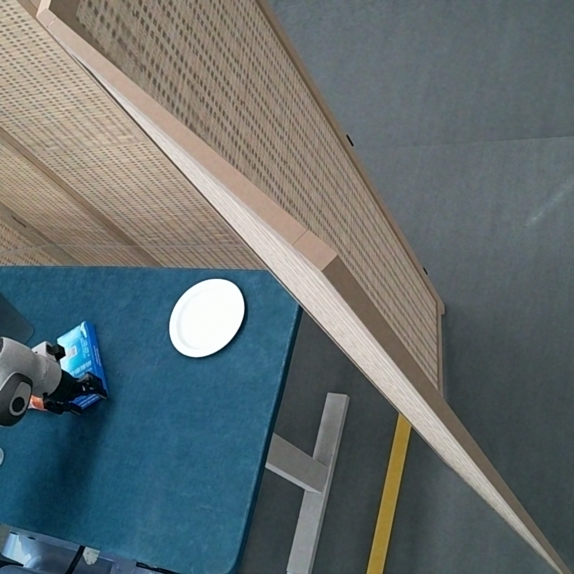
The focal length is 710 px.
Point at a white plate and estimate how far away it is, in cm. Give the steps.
Pixel: (200, 307)
Opposite edges: (176, 348), (237, 287)
Size in pixels = √((237 - 176)² + (348 - 287)²) = 86 px
True size ≈ 20.6 cm
Distance from the camera = focal length · true size / size in pixels = 710 · 20.6 / 86 = 170.1 cm
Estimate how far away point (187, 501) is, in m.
1.52
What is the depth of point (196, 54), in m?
1.04
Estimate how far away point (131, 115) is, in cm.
83.6
